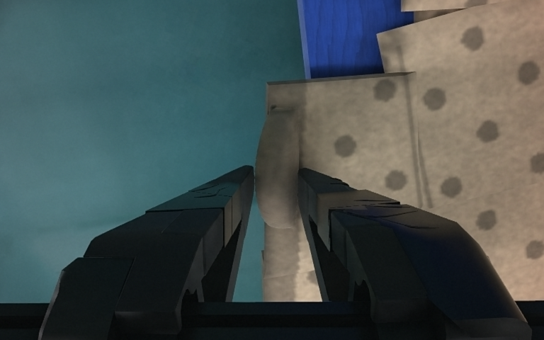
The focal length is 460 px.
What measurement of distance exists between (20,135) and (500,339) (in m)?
0.27

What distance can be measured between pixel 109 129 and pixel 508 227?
0.710 feet

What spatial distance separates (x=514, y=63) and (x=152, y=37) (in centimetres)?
18.6

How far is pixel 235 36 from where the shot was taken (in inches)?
10.29

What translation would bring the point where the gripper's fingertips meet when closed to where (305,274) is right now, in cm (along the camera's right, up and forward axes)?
(1.1, -4.2, 2.1)

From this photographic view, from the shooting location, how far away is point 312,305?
9.3 cm

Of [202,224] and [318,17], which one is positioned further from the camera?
[318,17]

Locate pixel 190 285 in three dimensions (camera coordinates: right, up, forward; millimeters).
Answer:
(-16, -23, 92)

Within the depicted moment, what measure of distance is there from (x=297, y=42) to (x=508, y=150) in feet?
0.44

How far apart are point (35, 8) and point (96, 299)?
22.7cm

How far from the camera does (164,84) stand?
0.873ft

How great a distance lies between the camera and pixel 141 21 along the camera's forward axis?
0.26 m

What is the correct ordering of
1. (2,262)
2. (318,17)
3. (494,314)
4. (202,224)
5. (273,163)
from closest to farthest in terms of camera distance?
(494,314), (202,224), (273,163), (318,17), (2,262)

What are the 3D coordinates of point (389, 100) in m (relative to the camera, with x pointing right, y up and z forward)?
(0.044, 0.026, 0.170)

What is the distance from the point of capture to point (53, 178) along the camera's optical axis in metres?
0.28

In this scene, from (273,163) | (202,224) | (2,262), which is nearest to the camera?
(202,224)

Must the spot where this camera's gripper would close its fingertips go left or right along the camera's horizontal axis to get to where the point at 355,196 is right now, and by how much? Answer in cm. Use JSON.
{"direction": "right", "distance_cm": 2.0}

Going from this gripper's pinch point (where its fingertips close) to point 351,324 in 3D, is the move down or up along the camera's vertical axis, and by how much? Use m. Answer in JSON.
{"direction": "down", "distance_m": 0.030}

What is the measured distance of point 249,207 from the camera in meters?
0.17

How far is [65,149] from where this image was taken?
10.73 inches

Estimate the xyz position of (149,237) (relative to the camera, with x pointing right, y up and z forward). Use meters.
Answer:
(-0.026, -0.015, 0.099)

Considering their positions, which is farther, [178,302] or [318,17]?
[318,17]

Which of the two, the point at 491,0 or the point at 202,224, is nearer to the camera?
the point at 202,224

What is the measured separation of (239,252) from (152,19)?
16.5 cm

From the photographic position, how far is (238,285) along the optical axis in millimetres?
297

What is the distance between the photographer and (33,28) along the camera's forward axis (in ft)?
0.84

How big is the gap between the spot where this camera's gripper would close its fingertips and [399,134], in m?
0.05
